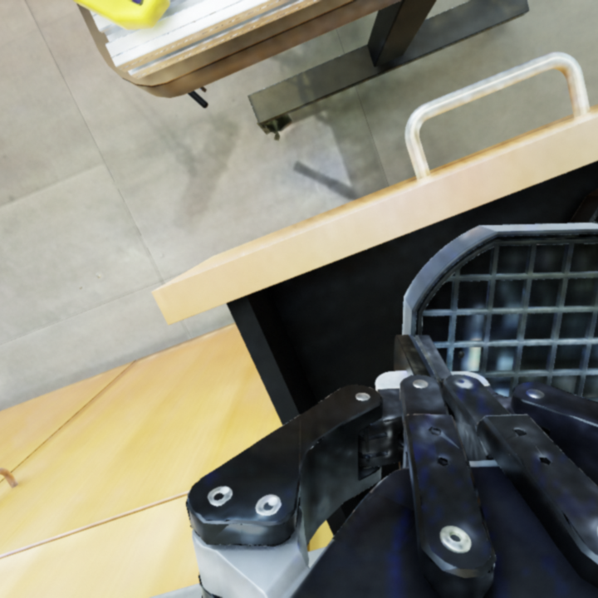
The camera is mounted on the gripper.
Q: I need to know whether the cabinet door near column 223, row 403 is less than 520 mm from the hand's fingertips. Answer yes or no.
A: yes
